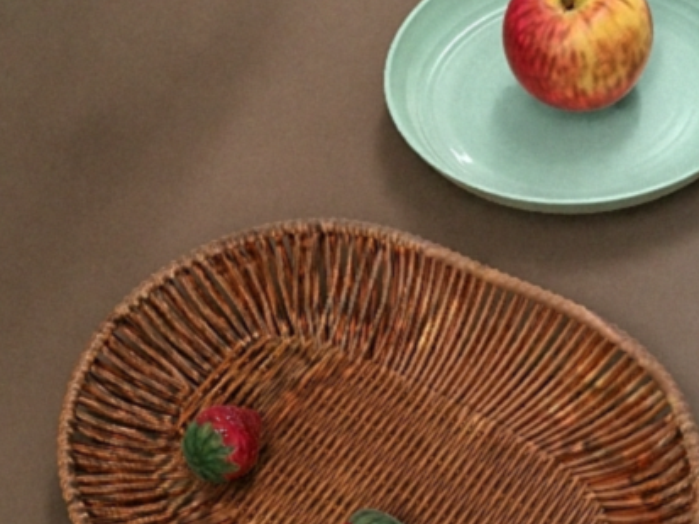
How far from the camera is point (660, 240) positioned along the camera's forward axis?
0.609 meters

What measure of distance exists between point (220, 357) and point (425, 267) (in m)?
0.107

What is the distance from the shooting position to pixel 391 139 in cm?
68.3

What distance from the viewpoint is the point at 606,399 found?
54.1cm

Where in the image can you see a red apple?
(603, 27)

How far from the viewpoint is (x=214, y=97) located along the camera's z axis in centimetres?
72.9

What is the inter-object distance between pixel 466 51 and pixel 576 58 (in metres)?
0.110

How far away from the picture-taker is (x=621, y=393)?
0.534 m

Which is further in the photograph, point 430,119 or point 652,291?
point 430,119

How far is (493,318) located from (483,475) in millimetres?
72

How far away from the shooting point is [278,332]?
0.614 metres

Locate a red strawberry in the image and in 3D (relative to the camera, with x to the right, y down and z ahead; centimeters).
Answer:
(205, 445), at (-5.9, 7.6, 53.7)

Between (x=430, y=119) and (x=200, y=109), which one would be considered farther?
(x=200, y=109)

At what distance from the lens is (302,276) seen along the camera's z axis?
1.995ft

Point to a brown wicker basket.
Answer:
(146, 489)

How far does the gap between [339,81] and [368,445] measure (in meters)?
0.244

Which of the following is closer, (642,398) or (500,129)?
(642,398)

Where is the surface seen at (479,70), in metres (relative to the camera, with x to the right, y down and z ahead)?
(0.071, -0.104, 0.697)

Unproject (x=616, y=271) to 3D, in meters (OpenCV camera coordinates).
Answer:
(0.125, 0.004, 0.602)

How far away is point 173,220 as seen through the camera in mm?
673
